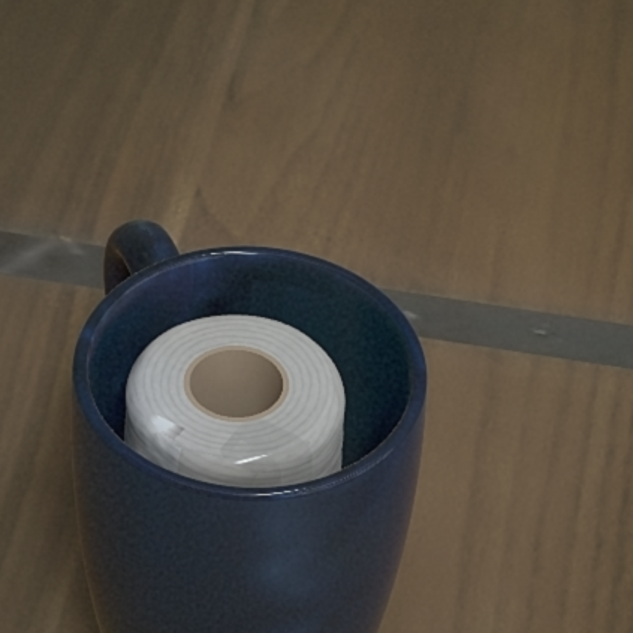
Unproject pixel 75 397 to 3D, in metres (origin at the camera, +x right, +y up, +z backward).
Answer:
(-0.055, -0.018, -0.620)

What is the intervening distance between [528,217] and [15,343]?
164mm

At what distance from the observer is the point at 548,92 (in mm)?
871

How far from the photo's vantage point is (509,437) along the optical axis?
2.496ft

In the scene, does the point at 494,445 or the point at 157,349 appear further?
the point at 494,445

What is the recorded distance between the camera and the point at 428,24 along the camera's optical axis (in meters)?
0.893

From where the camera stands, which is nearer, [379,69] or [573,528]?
[573,528]

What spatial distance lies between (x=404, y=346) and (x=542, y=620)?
0.113 metres

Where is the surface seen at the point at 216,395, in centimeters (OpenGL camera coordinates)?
(-2.4, -1.9, -64.5)

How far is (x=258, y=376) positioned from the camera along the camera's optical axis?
640 mm

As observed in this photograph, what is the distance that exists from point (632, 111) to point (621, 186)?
0.122ft

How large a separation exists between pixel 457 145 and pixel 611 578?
17.9 centimetres

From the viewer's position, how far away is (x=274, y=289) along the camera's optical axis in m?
0.662

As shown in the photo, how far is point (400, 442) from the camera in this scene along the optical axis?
613 millimetres

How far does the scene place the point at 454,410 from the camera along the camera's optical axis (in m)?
0.767

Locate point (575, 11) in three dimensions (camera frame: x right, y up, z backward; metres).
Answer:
(0.086, 0.102, -0.903)

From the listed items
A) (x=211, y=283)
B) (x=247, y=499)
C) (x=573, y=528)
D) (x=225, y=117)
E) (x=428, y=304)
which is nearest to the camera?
(x=247, y=499)

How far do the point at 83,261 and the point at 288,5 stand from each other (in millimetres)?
141

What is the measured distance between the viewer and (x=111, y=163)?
0.835m

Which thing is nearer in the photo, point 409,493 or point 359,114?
point 409,493

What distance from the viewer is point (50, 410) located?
75.9 centimetres

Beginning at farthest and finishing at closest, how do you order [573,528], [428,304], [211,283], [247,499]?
[428,304], [573,528], [211,283], [247,499]

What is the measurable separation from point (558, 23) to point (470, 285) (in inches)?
5.22
